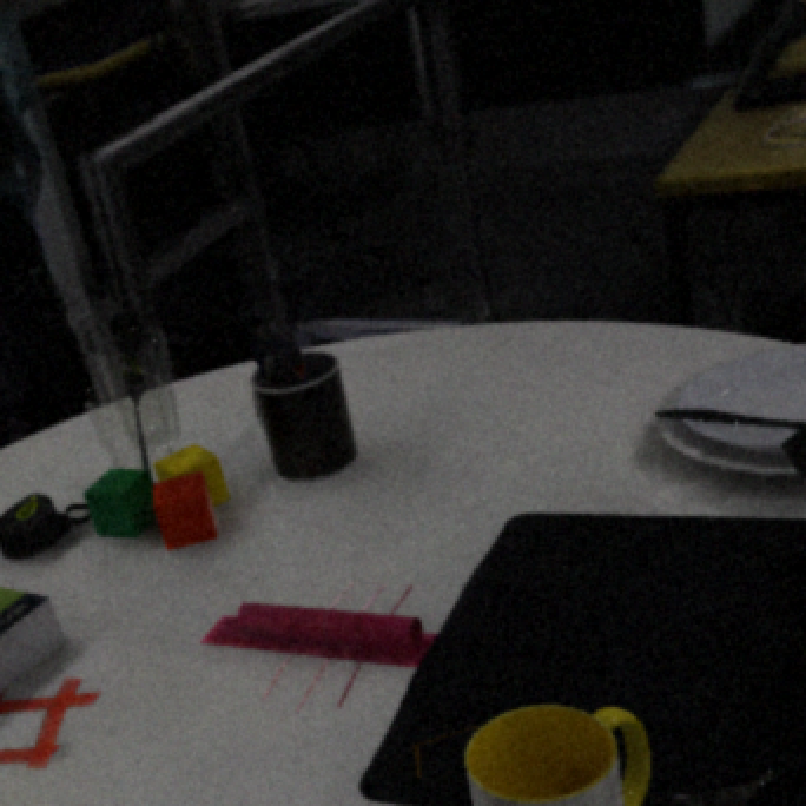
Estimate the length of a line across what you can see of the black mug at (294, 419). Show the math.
True size ≈ 8.5 cm
Edges: (261, 427), (348, 408)
Size in pixels = √((348 - 261)² + (427 - 408)²) = 89 px
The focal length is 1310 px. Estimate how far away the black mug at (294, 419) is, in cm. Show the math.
Distance from the camera = focal length × true size / size in pixels = 1310 × 8.5 / 89 = 125.1 cm
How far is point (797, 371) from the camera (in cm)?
118.0
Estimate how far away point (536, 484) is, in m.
1.17
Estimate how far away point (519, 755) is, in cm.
76.2
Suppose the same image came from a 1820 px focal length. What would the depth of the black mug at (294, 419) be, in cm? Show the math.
Distance from the camera = focal length × true size / size in pixels = 1820 × 8.5 / 89 = 173.8 cm
